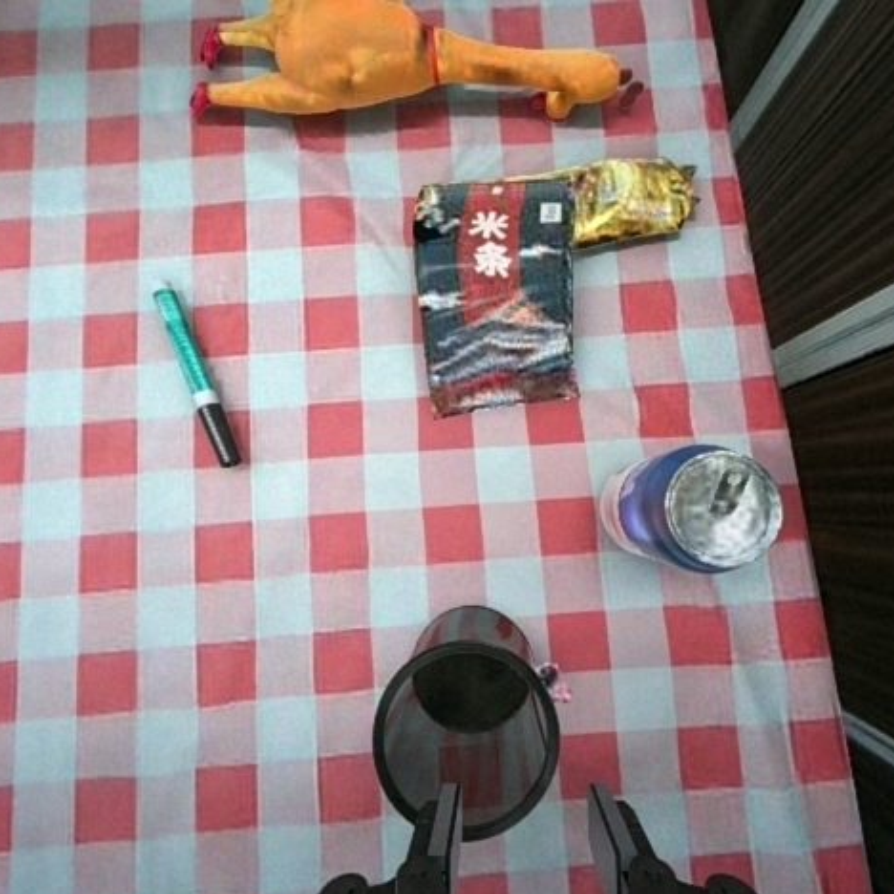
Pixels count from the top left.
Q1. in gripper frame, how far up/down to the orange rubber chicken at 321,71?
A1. Up 406 mm

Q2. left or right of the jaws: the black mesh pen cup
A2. Left

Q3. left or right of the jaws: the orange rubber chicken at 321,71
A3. Left

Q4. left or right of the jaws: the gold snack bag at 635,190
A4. Right

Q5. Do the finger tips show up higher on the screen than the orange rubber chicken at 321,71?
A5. No

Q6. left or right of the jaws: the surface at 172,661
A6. Left

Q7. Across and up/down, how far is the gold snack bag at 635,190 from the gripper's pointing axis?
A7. Right 89 mm; up 335 mm

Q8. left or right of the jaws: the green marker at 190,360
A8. Left

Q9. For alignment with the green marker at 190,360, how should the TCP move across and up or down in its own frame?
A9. Left 225 mm; up 213 mm

